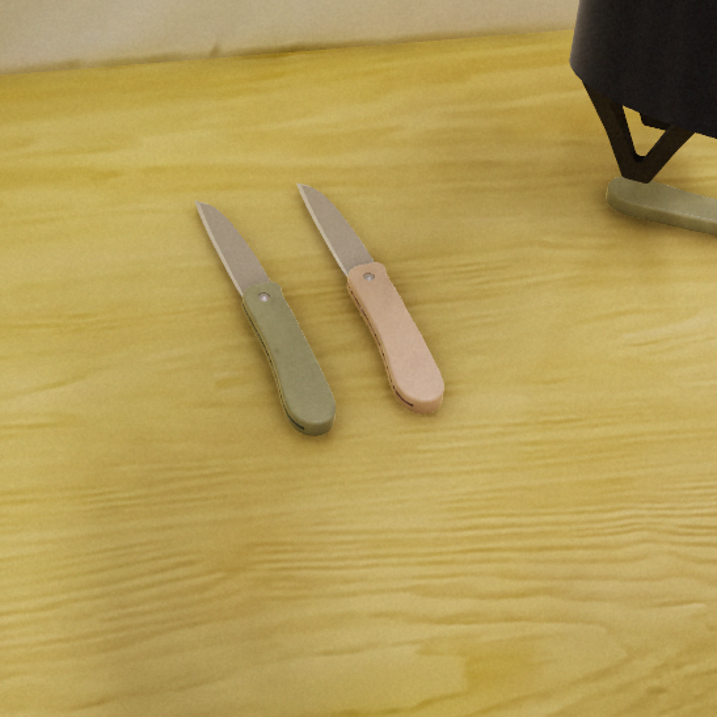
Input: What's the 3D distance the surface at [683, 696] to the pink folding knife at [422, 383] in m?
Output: 0.21
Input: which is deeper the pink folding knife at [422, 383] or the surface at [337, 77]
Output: surface at [337, 77]
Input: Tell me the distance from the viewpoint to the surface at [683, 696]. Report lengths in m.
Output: 1.09
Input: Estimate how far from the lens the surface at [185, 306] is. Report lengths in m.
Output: 1.24
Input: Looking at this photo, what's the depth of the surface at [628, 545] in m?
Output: 1.15
